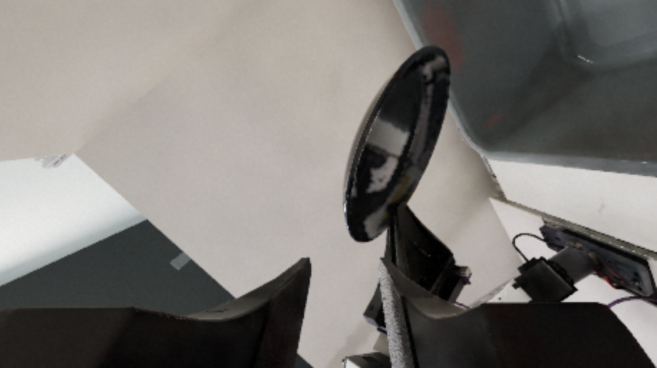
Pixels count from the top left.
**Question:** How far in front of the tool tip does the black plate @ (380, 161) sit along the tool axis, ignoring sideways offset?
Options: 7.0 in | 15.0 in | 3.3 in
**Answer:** 3.3 in

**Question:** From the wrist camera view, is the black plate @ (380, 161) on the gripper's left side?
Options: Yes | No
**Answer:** No

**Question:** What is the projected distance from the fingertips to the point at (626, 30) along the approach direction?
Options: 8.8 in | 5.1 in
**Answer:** 8.8 in

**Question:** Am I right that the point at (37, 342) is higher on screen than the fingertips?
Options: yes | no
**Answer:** no

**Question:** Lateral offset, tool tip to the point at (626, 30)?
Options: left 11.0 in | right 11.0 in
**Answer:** right 11.0 in

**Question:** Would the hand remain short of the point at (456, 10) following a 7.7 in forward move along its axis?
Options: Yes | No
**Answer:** Yes

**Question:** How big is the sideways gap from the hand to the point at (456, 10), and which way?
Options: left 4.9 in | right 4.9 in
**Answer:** right 4.9 in

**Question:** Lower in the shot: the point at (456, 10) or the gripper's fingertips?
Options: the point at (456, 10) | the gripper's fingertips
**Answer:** the gripper's fingertips

